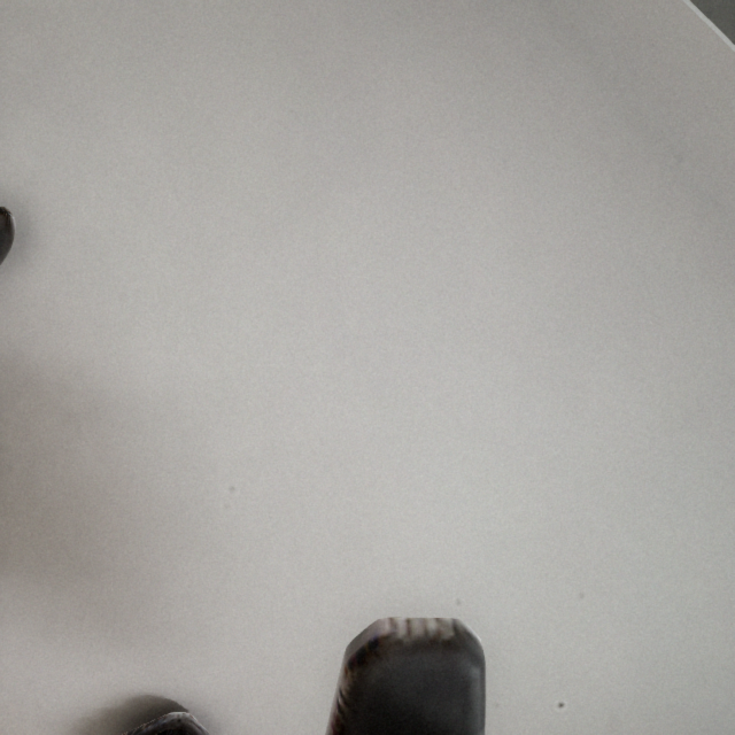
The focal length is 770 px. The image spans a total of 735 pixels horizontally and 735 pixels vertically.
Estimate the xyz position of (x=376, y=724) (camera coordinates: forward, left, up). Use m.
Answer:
(0.092, -0.001, -0.043)

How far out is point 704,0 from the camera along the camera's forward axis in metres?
0.659

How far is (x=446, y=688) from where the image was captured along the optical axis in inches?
3.59

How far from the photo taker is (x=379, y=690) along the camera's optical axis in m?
0.091

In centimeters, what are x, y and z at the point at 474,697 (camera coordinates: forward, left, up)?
(9.2, -1.3, -3.9)

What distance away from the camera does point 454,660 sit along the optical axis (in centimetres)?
9.1

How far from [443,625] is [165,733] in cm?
7.6

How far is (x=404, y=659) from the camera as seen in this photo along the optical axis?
90 mm

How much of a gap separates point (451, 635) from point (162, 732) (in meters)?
0.078

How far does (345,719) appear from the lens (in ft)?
0.304

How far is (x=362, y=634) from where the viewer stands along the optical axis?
0.096m

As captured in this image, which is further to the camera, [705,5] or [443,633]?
[705,5]

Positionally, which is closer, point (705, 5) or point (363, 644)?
point (363, 644)

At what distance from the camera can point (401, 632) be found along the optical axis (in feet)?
0.304

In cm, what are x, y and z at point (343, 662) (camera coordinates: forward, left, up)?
(9.5, 0.3, -3.6)

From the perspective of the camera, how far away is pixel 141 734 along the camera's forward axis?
0.139 m

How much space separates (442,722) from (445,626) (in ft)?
0.037

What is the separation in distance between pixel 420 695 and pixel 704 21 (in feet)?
0.340
